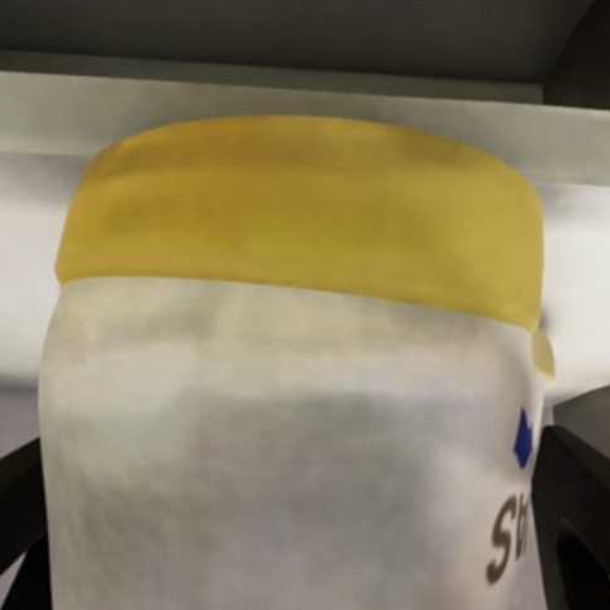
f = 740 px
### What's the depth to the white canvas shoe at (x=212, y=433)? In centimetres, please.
It's roughly 7.3 centimetres from the lens.

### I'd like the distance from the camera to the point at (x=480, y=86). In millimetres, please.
Maybe 452 millimetres.

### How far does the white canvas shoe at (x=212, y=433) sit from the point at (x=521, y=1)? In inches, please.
Around 14.7 inches, point to point.

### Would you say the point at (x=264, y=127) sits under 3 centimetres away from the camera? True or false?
false

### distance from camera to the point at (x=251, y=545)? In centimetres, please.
That's 7.2 centimetres.

